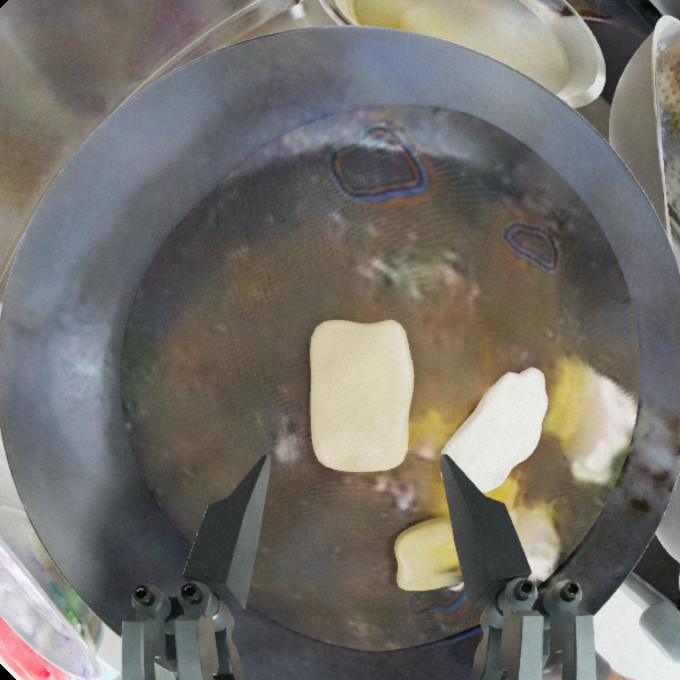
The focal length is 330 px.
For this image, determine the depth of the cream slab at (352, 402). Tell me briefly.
The depth of the cream slab at (352, 402) is 15.4 cm.
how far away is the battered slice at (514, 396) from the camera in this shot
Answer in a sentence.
The photo places the battered slice at (514, 396) at a depth of 15.5 cm.
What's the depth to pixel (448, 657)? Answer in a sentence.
The distance between the camera and pixel (448, 657) comes out to 13.3 cm.
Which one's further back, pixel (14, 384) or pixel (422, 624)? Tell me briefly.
For pixel (14, 384) versus pixel (422, 624), the deeper object is pixel (422, 624).
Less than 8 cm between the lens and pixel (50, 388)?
No
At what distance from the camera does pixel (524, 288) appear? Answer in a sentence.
Seen from the camera, pixel (524, 288) lies at a depth of 15.6 cm.
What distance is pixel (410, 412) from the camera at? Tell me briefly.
The range from the camera to pixel (410, 412) is 15.9 cm.
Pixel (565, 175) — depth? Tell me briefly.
The camera is separated from pixel (565, 175) by 13.4 cm.
